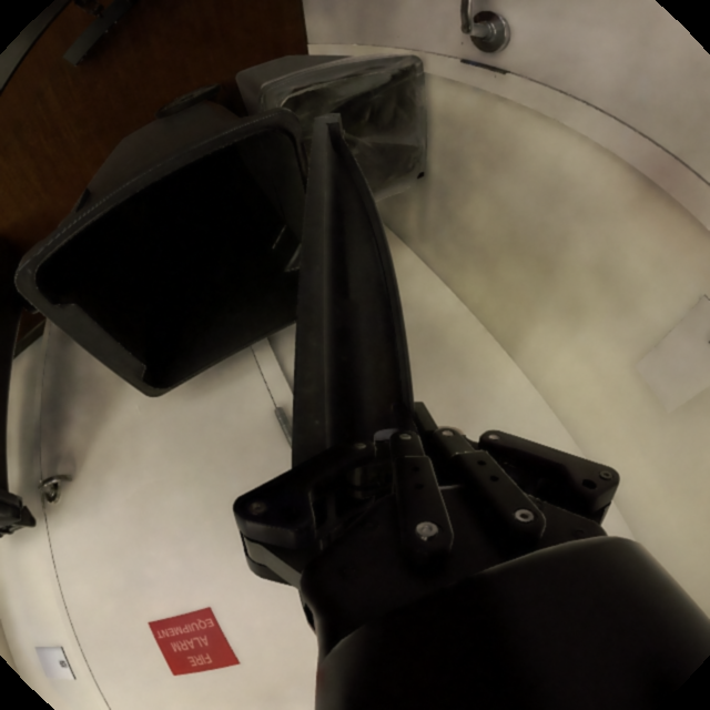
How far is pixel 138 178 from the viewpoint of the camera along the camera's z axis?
32.7 centimetres

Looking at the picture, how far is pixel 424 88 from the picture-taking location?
0.546 m

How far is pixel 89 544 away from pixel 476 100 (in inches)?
56.46

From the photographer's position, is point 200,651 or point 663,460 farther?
point 200,651

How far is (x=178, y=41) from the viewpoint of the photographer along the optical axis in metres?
0.583

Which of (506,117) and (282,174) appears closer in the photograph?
(506,117)

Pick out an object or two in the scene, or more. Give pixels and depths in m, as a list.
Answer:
- black trash bin [181,292]: 0.822 m

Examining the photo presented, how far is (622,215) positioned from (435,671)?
57.5 centimetres

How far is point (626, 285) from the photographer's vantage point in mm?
392

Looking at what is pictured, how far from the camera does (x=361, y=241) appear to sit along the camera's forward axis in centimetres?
25.4

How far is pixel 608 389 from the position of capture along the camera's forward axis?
1.682 ft

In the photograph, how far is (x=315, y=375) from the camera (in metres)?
0.146

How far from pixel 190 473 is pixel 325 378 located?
2.351ft

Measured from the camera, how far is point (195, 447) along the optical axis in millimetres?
715

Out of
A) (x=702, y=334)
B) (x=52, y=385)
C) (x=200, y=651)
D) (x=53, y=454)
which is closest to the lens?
(x=702, y=334)

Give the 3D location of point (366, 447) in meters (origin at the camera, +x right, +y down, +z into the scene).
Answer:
(0.004, 0.034, 0.113)

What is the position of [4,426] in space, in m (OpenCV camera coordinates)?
(-1.077, 0.220, 0.539)

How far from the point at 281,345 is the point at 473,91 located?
0.784 meters
